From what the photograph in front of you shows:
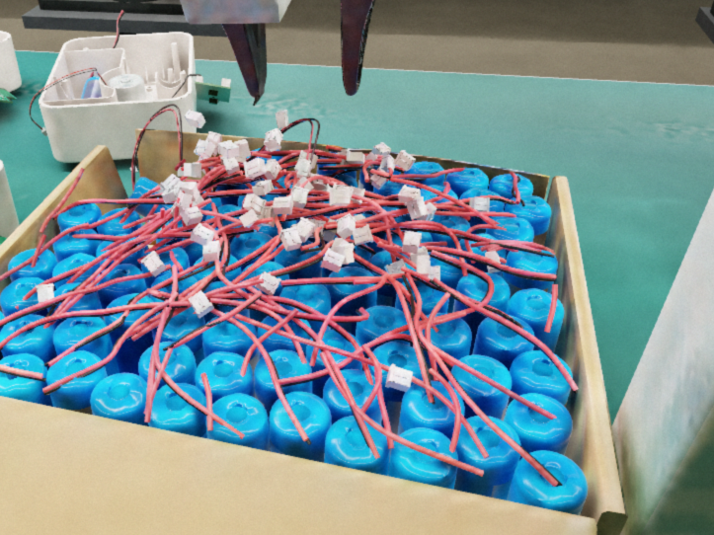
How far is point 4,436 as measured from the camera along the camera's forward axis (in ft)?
0.630

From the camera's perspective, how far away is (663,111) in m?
0.530

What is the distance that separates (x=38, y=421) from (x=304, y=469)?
3.08 inches

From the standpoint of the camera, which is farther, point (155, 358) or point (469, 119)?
point (469, 119)

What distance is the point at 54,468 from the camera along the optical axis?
0.189 meters

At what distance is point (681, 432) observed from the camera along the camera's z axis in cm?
16.9

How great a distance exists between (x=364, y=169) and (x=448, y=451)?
5.42 inches

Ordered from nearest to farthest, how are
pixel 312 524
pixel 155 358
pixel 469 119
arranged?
pixel 312 524, pixel 155 358, pixel 469 119

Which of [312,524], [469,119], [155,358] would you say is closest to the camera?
[312,524]

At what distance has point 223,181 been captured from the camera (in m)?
0.281

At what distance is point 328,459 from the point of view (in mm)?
196

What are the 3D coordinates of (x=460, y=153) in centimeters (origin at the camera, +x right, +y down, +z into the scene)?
(6.7, -7.5, 47.2)

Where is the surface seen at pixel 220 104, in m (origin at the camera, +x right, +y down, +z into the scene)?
(-0.104, -0.125, 0.524)

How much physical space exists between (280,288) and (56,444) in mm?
93

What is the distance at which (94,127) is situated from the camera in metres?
0.422

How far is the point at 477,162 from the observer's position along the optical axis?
46.3 cm

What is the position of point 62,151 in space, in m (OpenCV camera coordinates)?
(-0.188, -0.074, 0.428)

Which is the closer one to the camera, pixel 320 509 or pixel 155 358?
pixel 320 509

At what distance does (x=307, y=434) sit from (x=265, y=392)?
0.073 ft

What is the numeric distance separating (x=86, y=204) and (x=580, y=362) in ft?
0.647

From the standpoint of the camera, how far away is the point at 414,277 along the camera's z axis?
24.0 centimetres

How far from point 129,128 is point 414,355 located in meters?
0.283
